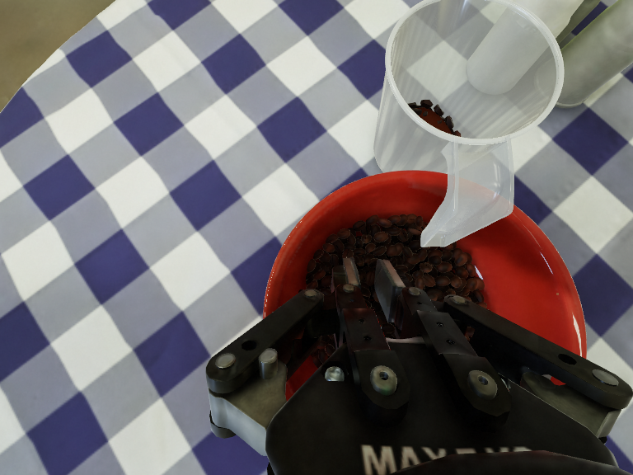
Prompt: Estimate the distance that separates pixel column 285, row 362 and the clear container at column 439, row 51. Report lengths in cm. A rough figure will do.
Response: 19 centimeters

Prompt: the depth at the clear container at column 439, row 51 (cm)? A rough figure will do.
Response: 16 centimeters

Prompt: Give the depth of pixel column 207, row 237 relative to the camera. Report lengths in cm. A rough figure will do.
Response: 20 centimeters

